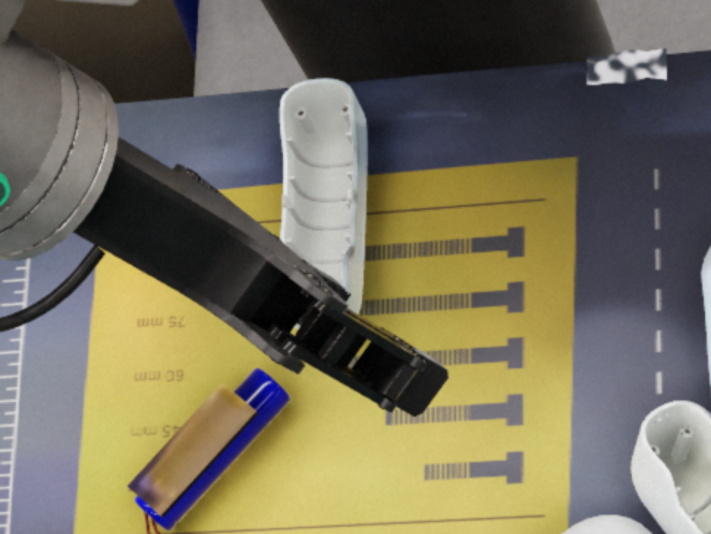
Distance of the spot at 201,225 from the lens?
around 813 mm
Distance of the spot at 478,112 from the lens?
around 1082 mm
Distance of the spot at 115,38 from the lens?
around 2029 mm
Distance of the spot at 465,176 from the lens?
around 1073 mm
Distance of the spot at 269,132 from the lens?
around 1101 mm
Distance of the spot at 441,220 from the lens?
around 1068 mm
